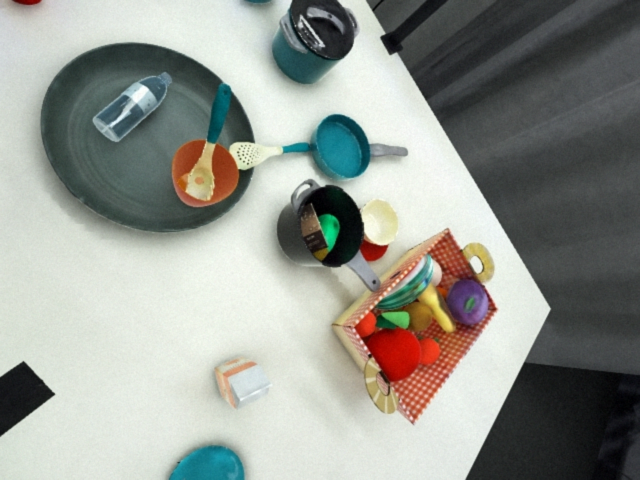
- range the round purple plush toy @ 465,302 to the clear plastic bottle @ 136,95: 0.559 m
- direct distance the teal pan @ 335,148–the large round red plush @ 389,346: 0.346 m
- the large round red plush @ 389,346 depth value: 0.509 m
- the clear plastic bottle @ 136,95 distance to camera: 0.446 m
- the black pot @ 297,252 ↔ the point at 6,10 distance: 0.457 m
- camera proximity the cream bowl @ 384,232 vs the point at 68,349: The point at 68,349
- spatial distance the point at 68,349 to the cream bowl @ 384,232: 0.487 m
